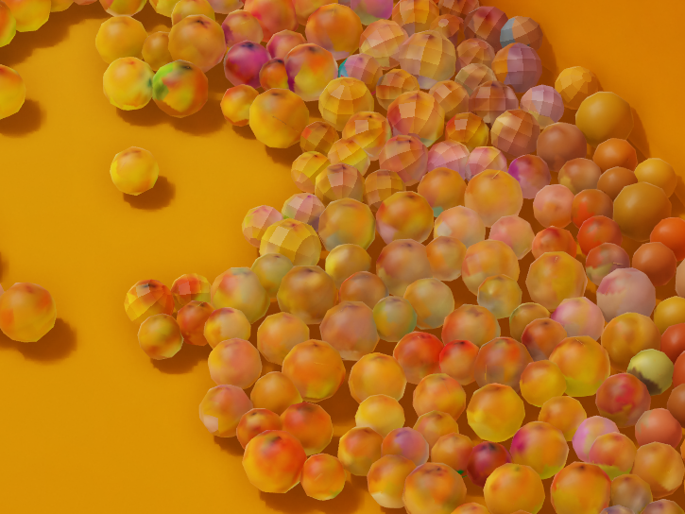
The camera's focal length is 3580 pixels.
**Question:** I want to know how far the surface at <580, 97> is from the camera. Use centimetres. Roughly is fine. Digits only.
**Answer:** 59

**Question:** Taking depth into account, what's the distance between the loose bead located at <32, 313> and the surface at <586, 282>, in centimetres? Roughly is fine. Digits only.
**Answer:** 9

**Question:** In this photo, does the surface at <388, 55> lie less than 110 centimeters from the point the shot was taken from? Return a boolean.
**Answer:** True

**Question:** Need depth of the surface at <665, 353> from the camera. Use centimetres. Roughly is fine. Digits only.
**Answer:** 55

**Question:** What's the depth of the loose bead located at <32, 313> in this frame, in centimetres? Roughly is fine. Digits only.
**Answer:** 57

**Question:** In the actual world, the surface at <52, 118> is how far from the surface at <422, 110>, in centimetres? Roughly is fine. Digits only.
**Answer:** 7

